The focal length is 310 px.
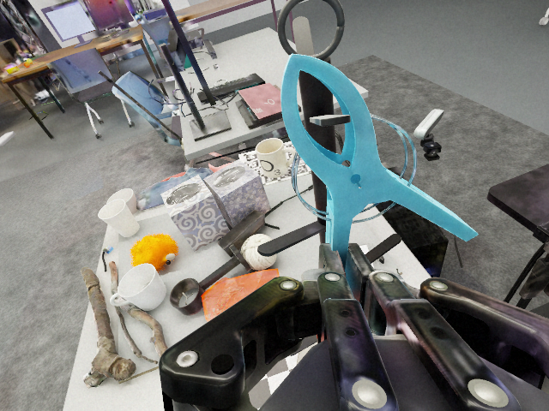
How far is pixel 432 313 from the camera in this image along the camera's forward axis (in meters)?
0.093

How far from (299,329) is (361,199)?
0.211 ft

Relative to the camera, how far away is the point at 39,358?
5.019ft

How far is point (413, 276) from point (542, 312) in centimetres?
88.2

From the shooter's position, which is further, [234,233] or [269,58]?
[269,58]

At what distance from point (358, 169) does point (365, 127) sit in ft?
0.060

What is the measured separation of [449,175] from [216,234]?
1.615 metres

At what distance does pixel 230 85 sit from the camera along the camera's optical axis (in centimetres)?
157.6

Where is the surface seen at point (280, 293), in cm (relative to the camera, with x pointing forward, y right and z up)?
(11.2, 0.2, -3.2)

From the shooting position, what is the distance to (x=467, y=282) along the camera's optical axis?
1.354 metres

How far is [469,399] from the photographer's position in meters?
0.065

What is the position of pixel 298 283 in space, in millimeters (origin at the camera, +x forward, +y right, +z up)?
(119, 9, -30)

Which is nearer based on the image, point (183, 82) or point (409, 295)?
point (409, 295)

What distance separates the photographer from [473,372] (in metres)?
0.071

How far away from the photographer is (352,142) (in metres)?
0.153

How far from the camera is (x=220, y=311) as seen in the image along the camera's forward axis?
0.625 meters

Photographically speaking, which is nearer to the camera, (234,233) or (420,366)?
(420,366)
